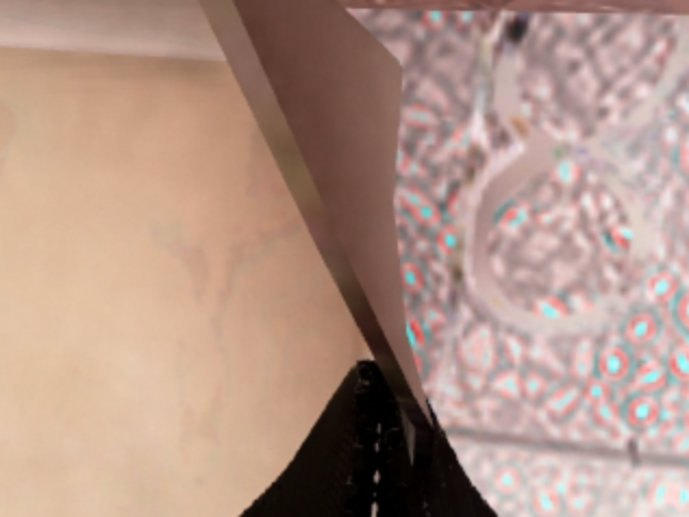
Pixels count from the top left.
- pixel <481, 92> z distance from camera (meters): 0.236
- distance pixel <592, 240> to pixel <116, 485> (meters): 0.201
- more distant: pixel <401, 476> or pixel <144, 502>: pixel <144, 502>
